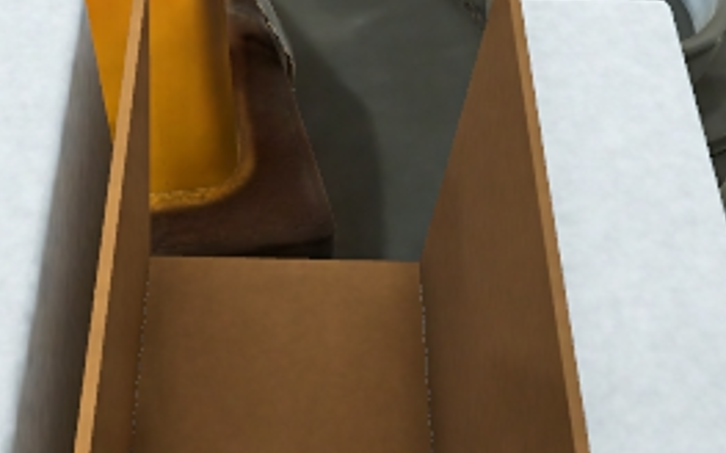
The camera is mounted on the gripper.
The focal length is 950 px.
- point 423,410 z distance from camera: 23 cm
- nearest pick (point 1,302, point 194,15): point 1,302
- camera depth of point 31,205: 14 cm
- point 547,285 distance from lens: 13 cm
